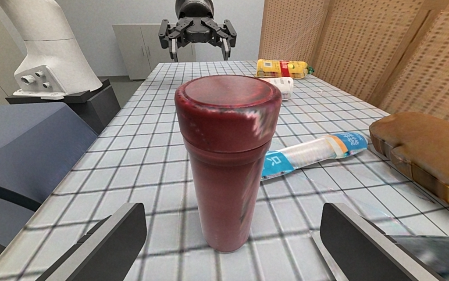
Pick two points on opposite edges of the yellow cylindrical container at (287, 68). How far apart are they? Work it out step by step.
Actual size ≈ 20.2 cm
Opposite edges: (257, 67), (308, 70)
Size in pixels = √((308 − 257)² + (70 − 67)²) = 51 px
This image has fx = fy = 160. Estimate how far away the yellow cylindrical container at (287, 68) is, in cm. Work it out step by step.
Depth = focal length × actual size ÷ size in pixels = 160 × 20.2 ÷ 51 = 63.4 cm
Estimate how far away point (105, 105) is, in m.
0.572
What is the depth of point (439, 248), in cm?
15.9
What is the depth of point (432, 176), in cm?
20.8
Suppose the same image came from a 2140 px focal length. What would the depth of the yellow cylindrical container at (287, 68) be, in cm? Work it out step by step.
Depth = focal length × actual size ÷ size in pixels = 2140 × 20.2 ÷ 51 = 847.6 cm
